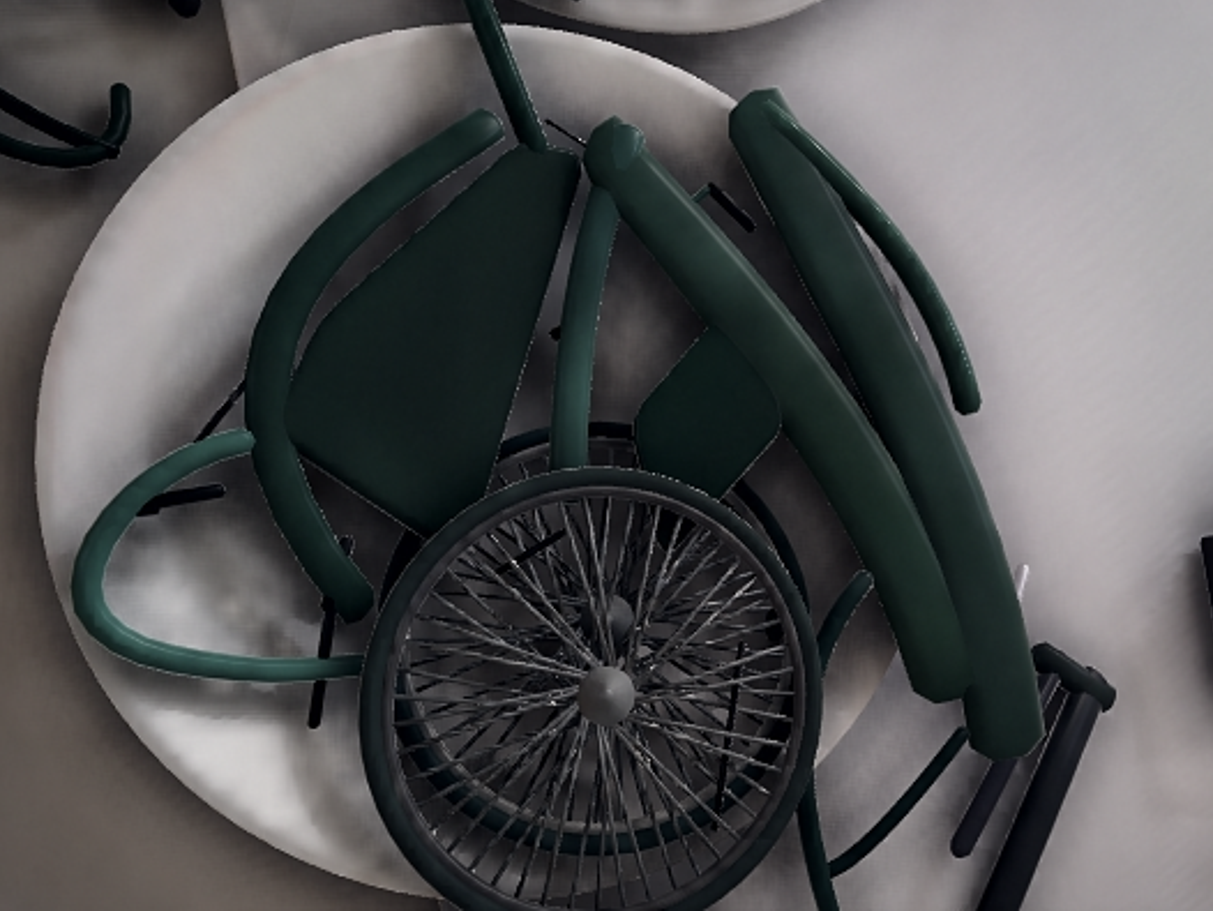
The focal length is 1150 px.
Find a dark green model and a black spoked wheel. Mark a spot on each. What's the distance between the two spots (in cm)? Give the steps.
Dark green model: at (455, 333), depth ≈ 17.3 cm
Black spoked wheel: at (612, 688), depth ≈ 16.4 cm
Difference across the image ≈ 5.7 cm
Depth difference = 17.3 - 16.4 = 0.9 cm
Straight-line distance = √(difference across the image² + depth difference²) = √(5.7² + 0.9²) = 5.8 cm
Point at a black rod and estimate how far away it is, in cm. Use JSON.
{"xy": [1013, 863], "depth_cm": 19.9}
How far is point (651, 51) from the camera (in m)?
0.212
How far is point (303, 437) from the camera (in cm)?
16.1
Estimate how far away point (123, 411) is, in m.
0.159
